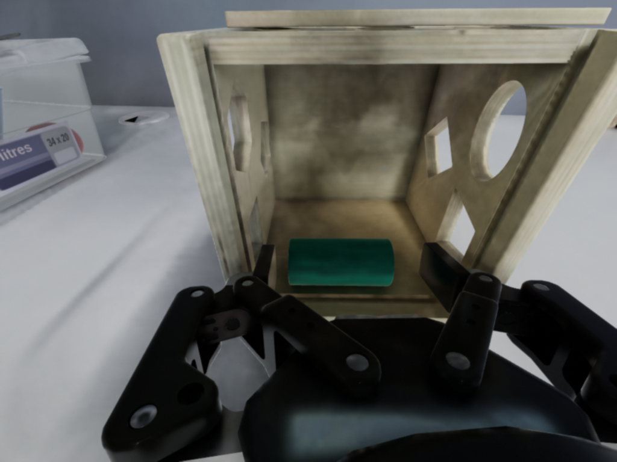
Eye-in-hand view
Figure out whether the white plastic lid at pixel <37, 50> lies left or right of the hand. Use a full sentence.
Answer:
Relative to the gripper, the white plastic lid at pixel <37, 50> is on the left.
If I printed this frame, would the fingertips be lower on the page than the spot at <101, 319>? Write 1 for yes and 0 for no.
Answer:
0.
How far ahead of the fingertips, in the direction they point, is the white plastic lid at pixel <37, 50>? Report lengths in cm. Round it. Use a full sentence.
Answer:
The axial distance from the jaws to the white plastic lid at pixel <37, 50> is 16 cm.
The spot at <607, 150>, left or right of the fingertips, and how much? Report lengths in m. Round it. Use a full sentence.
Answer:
The side-to-side move that centers the gripper on the spot at <607, 150> is 0.39 m right.
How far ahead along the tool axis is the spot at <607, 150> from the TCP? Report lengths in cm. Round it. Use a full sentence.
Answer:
The gripper's remaining advance to be level with the spot at <607, 150> is 22 cm.
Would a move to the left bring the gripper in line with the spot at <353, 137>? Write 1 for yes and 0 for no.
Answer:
0
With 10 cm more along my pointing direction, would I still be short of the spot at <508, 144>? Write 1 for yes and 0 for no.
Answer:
1
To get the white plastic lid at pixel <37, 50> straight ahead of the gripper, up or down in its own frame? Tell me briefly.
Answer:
Move the gripper up.
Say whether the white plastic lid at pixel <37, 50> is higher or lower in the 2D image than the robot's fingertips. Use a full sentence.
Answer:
In the 2D image, the white plastic lid at pixel <37, 50> appears higher than the robot's fingertips.
